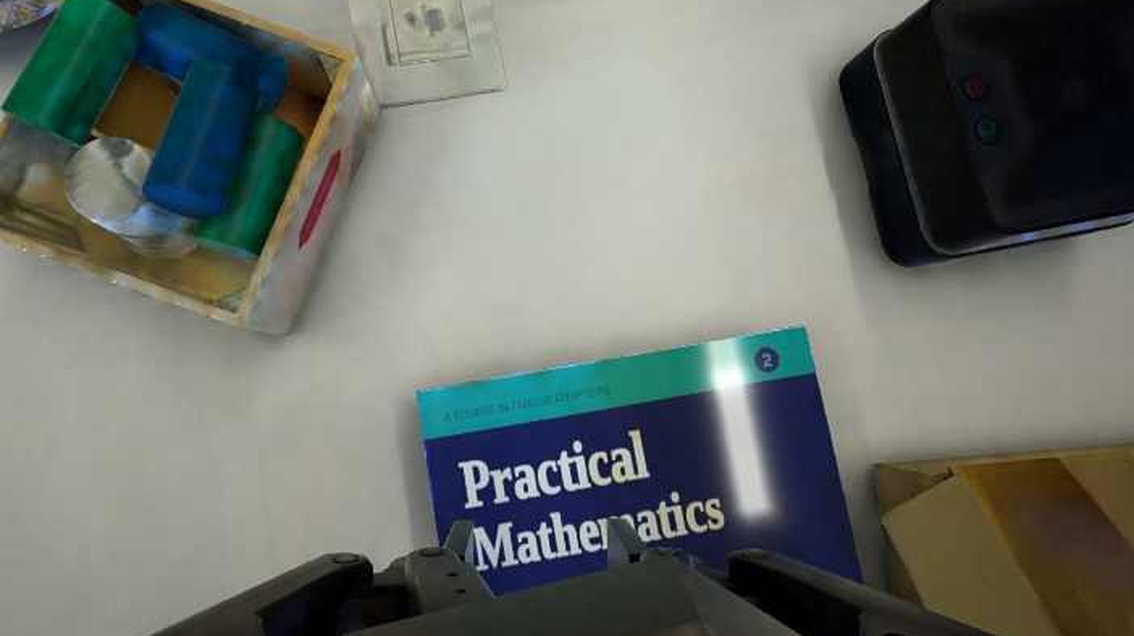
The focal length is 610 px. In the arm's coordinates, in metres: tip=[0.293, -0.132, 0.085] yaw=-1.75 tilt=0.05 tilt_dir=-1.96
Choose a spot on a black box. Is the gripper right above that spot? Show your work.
Black box: at (1018, 104)
Spot straight below the gripper: (525, 499)
Error right in the picture ≈ 0.224 m
Error up in the picture ≈ 0.177 m
Picture right, in the arm's axes = (cos(yaw), sin(yaw)) = (cos(-1.75), sin(-1.75)) = (-0.178, -0.984)
Picture up, in the arm's axes = (-sin(yaw), cos(yaw)) = (0.984, -0.178)
Move = error right × picture right + error up × picture up = 0.224 × (-0.178, -0.984) + 0.177 × (0.984, -0.178) = (0.134, -0.252) m
New position = tip + move = (0.293, -0.132) + (0.134, -0.252) = (0.427, -0.384) m
Length of the move = √(0.134² + (-0.252)²) = 0.285 m
Lined up (within 0.02 m)? 0.285 ≥ 0.02, so no
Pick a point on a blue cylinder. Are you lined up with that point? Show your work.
Blue cylinder: at (189, 165)
Spot straight below the gripper: (525, 499)
Error right in the picture ≈ -0.133 m
Error up in the picture ≈ 0.135 m
Picture right, in the arm's axes = (cos(yaw), sin(yaw)) = (cos(-1.75), sin(-1.75)) = (-0.178, -0.984)
Picture up, in the arm's axes = (-sin(yaw), cos(yaw)) = (0.984, -0.178)
Move = error right × picture right + error up × picture up = -0.133 × (-0.178, -0.984) + 0.135 × (0.984, -0.178) = (0.157, 0.107) m
New position = tip + move = (0.293, -0.132) + (0.157, 0.107) = (0.450, -0.025) m
Length of the move = √(0.157² + 0.107²) = 0.190 m
Lined up (within 0.02 m)? 0.190 ≥ 0.02, so no
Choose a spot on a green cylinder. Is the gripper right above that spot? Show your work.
Green cylinder: at (71, 81)
Spot straight below the gripper: (525, 499)
Error right in the picture ≈ -0.188 m
Error up in the picture ≈ 0.174 m
Picture right, in the arm's axes = (cos(yaw), sin(yaw)) = (cos(-1.75), sin(-1.75)) = (-0.178, -0.984)
Picture up, in the arm's axes = (-sin(yaw), cos(yaw)) = (0.984, -0.178)
Move = error right × picture right + error up × picture up = -0.188 × (-0.178, -0.984) + 0.174 × (0.984, -0.178) = (0.205, 0.154) m
New position = tip + move = (0.293, -0.132) + (0.205, 0.154) = (0.498, 0.022) m
Length of the move = √(0.205² + 0.154²) = 0.256 m
Lined up (within 0.02 m)? 0.256 ≥ 0.02, so no
